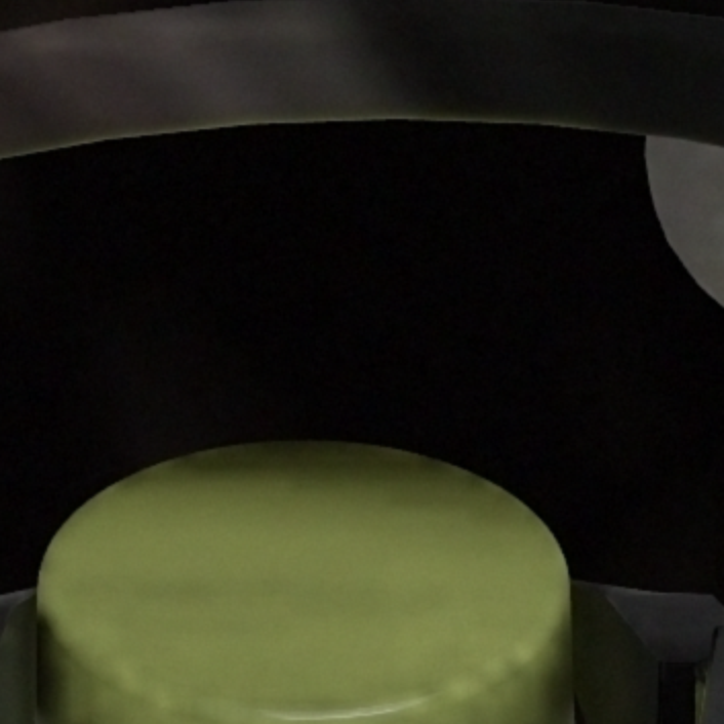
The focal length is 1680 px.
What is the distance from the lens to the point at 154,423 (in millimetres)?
288

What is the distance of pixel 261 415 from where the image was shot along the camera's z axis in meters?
0.289

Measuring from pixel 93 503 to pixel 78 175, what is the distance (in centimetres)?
5.6

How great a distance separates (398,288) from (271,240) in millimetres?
23

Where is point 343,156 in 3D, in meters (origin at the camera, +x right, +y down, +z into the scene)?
(-0.003, -0.031, 0.251)

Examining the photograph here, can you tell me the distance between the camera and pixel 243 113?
0.330 feet

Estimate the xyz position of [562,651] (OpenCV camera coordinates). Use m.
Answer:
(0.024, 0.034, 0.201)

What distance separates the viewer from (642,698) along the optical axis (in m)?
0.175

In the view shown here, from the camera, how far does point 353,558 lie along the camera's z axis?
20.8cm

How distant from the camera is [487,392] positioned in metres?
0.289

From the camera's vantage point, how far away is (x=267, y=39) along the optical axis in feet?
0.309

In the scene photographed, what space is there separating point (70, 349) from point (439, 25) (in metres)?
0.189

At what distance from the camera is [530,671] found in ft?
0.632

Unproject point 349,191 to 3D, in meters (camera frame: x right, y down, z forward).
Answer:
(-0.002, -0.026, 0.256)

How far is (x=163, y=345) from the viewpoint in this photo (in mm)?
276

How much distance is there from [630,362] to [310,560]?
3.81 inches
